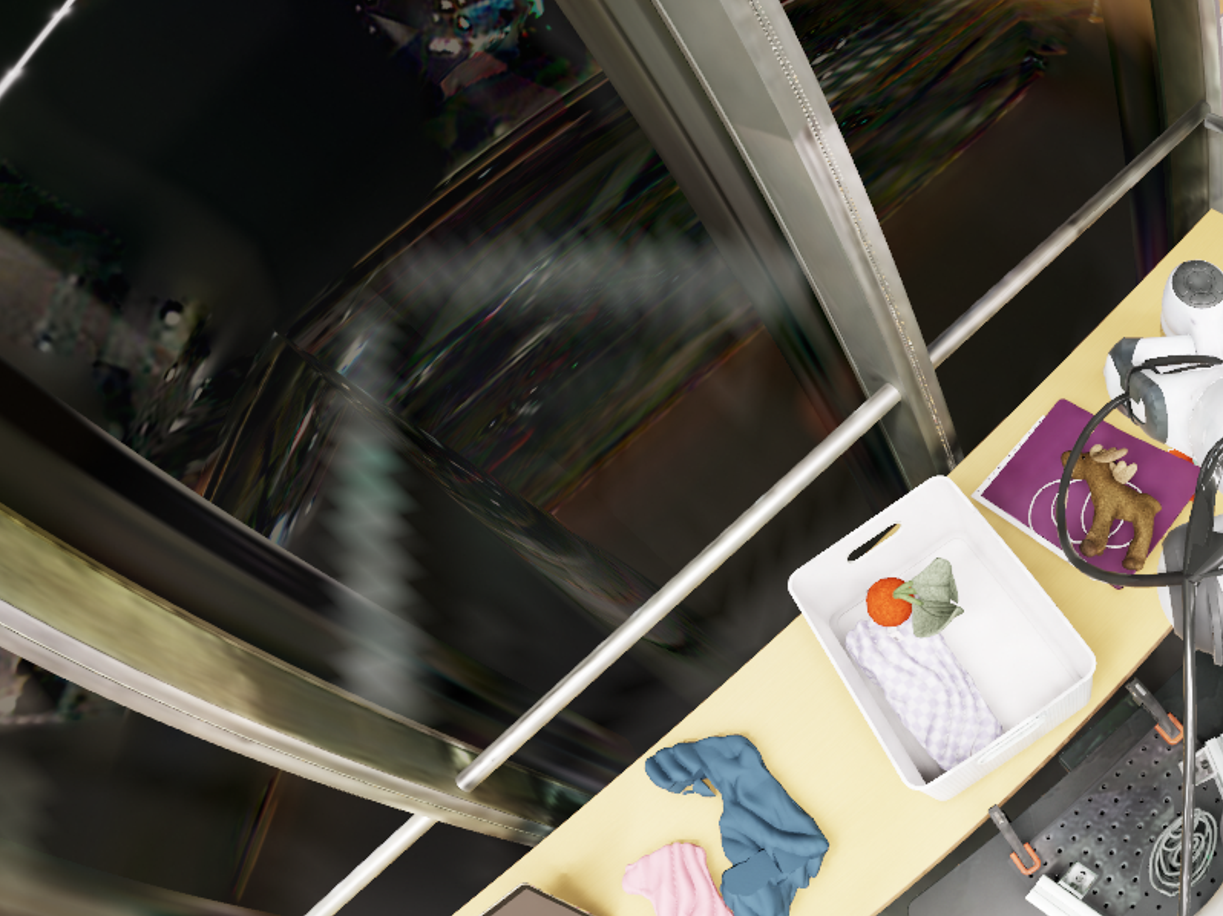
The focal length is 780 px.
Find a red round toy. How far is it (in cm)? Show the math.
Location: (891, 601)
Opposite edges: (873, 620), (957, 588)
Size in the image = √((957 − 873)² + (620 − 588)²) = 90 px
Real size ≈ 12.9 cm
Distance from the camera = focal length × real size ÷ size in the image = 780 × 12.9 ÷ 90 = 111.8 cm
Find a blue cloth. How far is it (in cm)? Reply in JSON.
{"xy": [750, 794], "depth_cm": 114.0}
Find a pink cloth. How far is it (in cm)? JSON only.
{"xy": [684, 880], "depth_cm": 110.9}
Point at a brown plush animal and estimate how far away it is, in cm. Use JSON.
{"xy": [1141, 506], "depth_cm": 105.1}
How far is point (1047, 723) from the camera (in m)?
0.975
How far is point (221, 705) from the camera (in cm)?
82.4
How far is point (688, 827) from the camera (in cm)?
119.6
